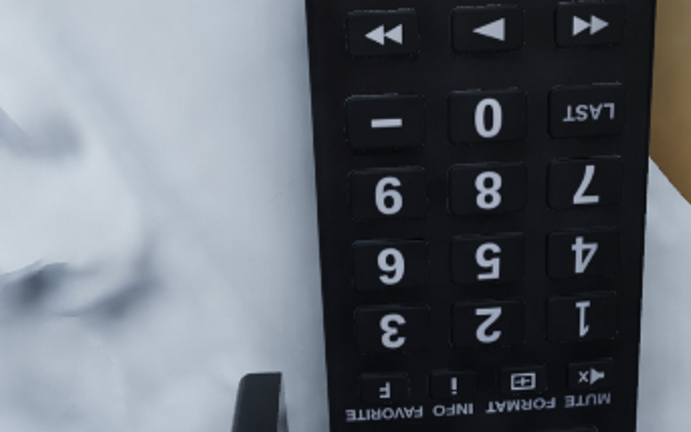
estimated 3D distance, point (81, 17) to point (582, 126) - 3 in
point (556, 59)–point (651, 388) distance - 3 in
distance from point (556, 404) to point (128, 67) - 3 in
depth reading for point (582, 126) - 6 in
